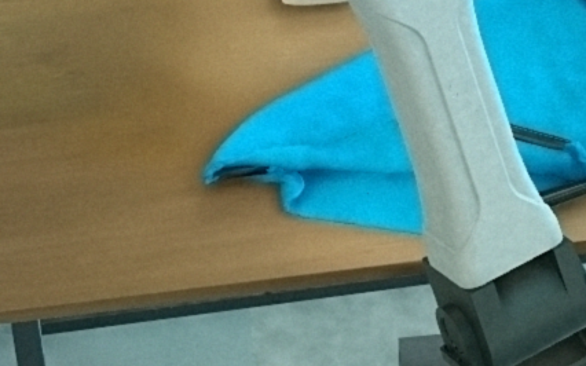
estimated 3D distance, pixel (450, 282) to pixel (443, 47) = 0.15 m.
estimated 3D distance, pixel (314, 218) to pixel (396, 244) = 0.05 m.
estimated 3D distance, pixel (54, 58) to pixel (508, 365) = 0.41 m.
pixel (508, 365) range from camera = 1.79 m.
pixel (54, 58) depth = 2.04 m.
